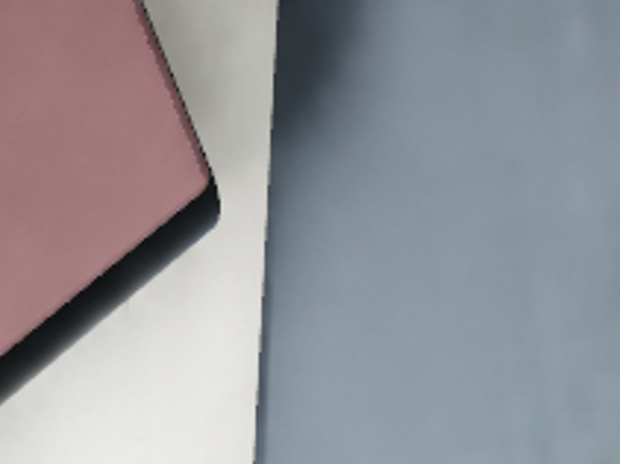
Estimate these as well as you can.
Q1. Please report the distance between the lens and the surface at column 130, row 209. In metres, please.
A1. 0.100

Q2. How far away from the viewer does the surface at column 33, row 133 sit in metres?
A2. 0.094

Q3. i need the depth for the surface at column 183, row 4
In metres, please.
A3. 0.117

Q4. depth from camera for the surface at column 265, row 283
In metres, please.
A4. 0.125

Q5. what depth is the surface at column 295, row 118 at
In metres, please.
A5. 0.122

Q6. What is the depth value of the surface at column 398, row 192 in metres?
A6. 0.124

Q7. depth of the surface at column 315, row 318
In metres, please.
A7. 0.126

